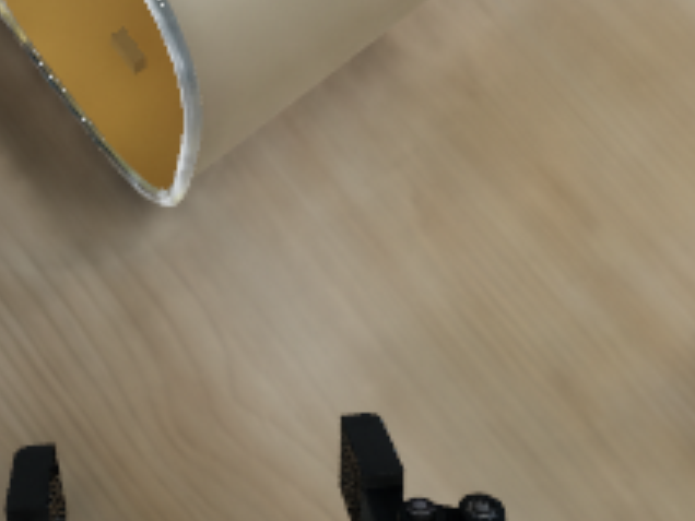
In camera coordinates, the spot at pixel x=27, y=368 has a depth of 31 cm.
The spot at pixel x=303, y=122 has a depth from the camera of 36 cm.
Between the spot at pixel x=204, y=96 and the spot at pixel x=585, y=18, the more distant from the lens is the spot at pixel x=585, y=18.
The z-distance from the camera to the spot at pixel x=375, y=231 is 36 cm.
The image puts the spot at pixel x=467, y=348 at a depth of 36 cm.
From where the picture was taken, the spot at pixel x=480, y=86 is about 39 cm away.
